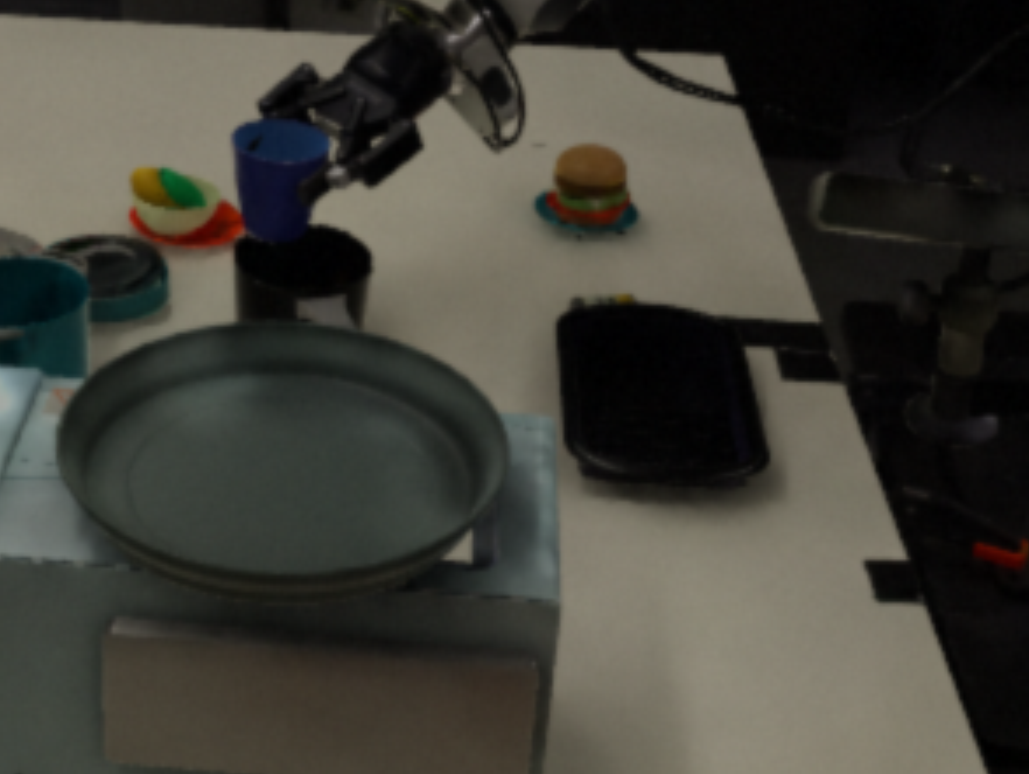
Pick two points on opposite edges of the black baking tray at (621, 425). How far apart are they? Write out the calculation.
Real size ≈ 15.4 cm
Edges: (560, 395), (755, 395)
Apparent size = 755 - 560 = 195 px
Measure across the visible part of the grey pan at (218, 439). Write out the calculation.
Real size ≈ 24.7 cm
Edges: (56, 464), (507, 464)
Apparent size = 507 - 56 = 451 px
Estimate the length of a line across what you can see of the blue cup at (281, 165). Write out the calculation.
Real size ≈ 10.2 cm
Edges: (281, 119), (281, 241)
Apparent size = 241 - 119 = 122 px
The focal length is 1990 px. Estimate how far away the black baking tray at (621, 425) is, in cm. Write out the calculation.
Depth = focal length · real size / apparent size = 1990 · 15.4 / 195 = 157.2 cm
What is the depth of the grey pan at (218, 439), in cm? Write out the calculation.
Depth = focal length · real size / apparent size = 1990 · 24.7 / 451 = 109.0 cm
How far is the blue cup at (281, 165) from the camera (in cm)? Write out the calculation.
Depth = focal length · real size / apparent size = 1990 · 10.2 / 122 = 166.4 cm
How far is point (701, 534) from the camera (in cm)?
144.2
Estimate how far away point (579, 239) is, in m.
1.847
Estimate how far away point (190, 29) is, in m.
2.264
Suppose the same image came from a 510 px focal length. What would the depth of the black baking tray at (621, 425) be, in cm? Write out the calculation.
Depth = focal length · real size / apparent size = 510 · 15.4 / 195 = 40.3 cm
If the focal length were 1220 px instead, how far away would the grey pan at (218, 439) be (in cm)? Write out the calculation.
Depth = focal length · real size / apparent size = 1220 · 24.7 / 451 = 66.8 cm
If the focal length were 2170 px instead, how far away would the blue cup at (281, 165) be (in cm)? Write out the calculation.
Depth = focal length · real size / apparent size = 2170 · 10.2 / 122 = 181.4 cm
